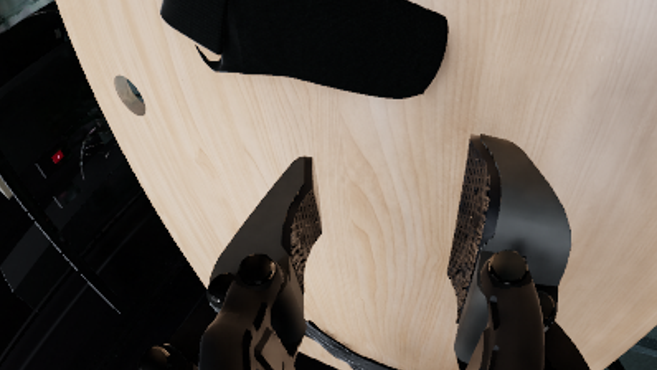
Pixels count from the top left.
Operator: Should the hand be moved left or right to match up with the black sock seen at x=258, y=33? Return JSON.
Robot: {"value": "left"}
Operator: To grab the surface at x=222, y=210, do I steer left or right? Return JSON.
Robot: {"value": "left"}
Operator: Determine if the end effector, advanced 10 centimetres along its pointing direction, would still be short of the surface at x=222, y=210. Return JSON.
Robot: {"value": true}
